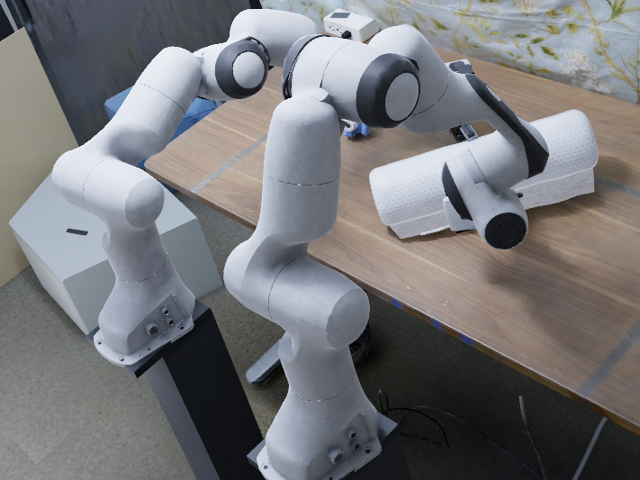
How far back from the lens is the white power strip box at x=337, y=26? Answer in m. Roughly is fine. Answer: 2.7 metres.
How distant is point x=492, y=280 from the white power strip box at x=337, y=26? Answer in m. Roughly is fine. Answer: 1.0 metres.
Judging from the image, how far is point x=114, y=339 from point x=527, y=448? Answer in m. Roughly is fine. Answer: 1.2 metres.
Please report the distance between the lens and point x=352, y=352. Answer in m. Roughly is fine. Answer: 3.0 metres.
